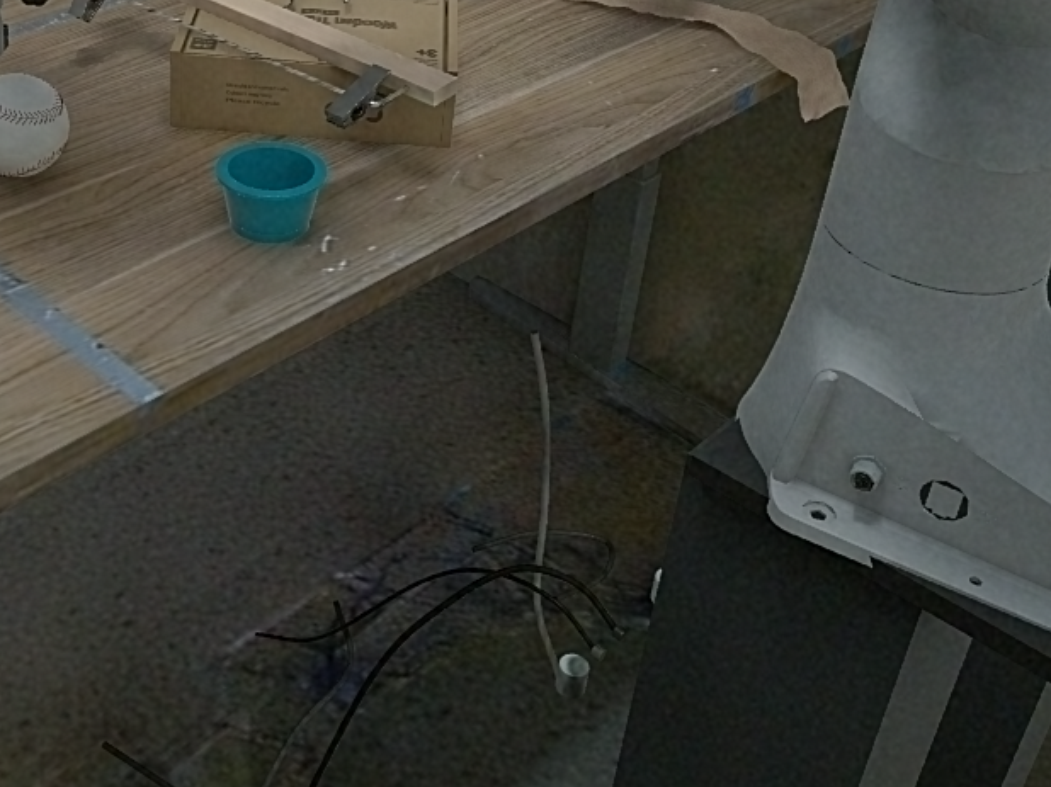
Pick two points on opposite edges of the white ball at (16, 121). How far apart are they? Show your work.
Actual span ≈ 7.2 cm
Edges: (16, 73), (16, 176)
Apparent span = 176 - 73 = 103 px
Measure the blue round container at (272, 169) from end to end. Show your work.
Actual span ≈ 6.1 cm
Edges: (224, 192), (317, 192)
Apparent span = 317 - 224 = 93 px
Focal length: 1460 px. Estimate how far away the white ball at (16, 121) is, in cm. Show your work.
Distance = focal length × actual span / apparent span = 1460 × 7.2 / 103 = 102.1 cm
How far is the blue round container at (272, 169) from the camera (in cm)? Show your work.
Distance = focal length × actual span / apparent span = 1460 × 6.1 / 93 = 95.8 cm
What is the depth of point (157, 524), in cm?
193.7
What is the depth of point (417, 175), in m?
1.065
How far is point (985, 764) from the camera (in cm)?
135.1
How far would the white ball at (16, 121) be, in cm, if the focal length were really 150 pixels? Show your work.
Distance = focal length × actual span / apparent span = 150 × 7.2 / 103 = 10.5 cm
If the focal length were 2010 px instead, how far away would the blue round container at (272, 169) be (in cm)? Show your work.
Distance = focal length × actual span / apparent span = 2010 × 6.1 / 93 = 131.8 cm
